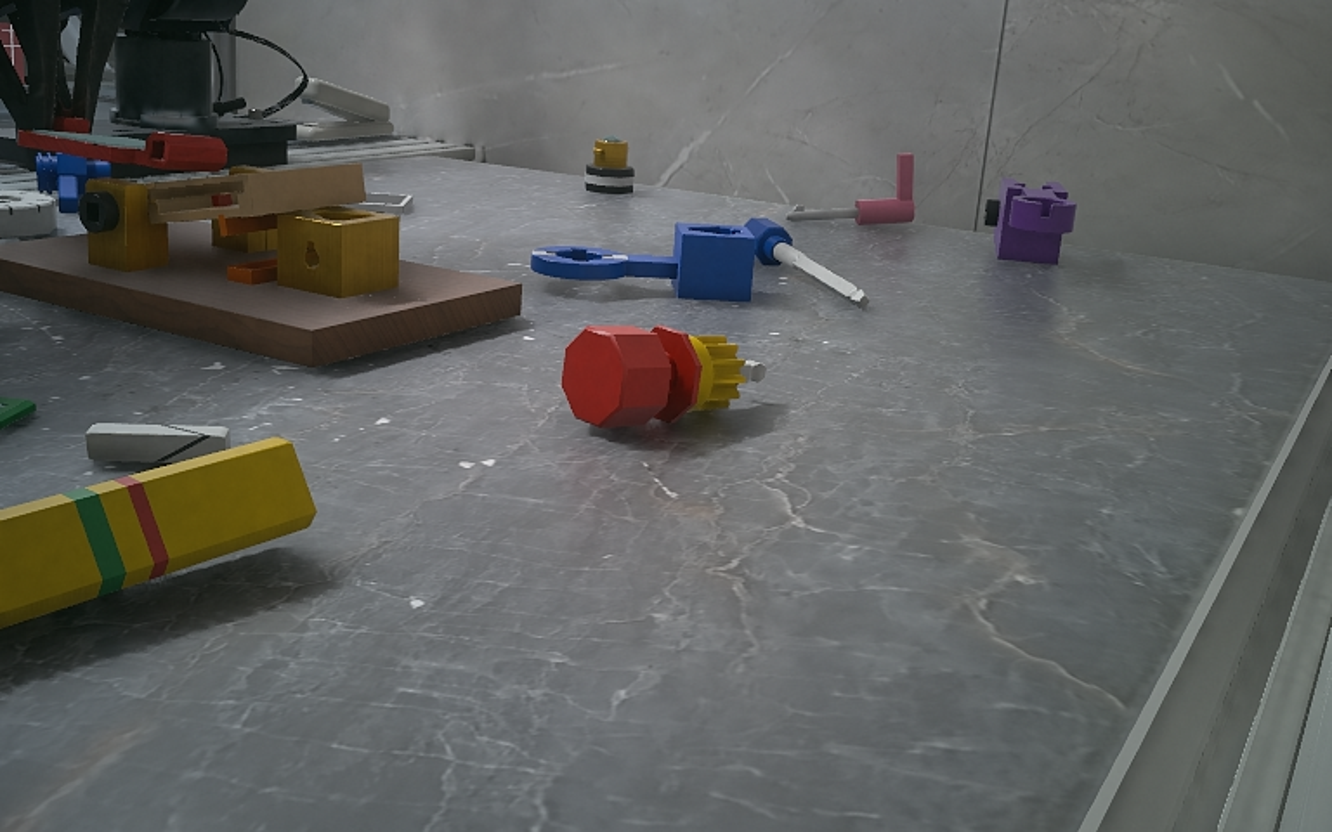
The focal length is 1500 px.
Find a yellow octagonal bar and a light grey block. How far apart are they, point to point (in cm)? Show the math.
Yellow octagonal bar: at (111, 522), depth ≈ 33.9 cm
Light grey block: at (170, 449), depth ≈ 44.3 cm
Offset in the image plane ≈ 2.6 cm
Depth offset = 44.3 - 33.9 = 10.4 cm
Distance = sqrt(offset in the image plane^2 + depth offset^2) = sqrt(2.6^2 + 10.4^2) = 10.7 cm
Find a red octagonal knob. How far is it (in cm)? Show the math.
Location: (592, 383)
Edges: (664, 325), (664, 421)
Size in pixels = 421 - 325 = 96 px
Physical size ≈ 3.3 cm
Distance from the camera = focal length * physical size / size in pixels = 1500 * 3.3 / 96 = 51.6 cm
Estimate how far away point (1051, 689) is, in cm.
34.0
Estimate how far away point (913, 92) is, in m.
1.112
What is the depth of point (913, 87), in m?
1.111
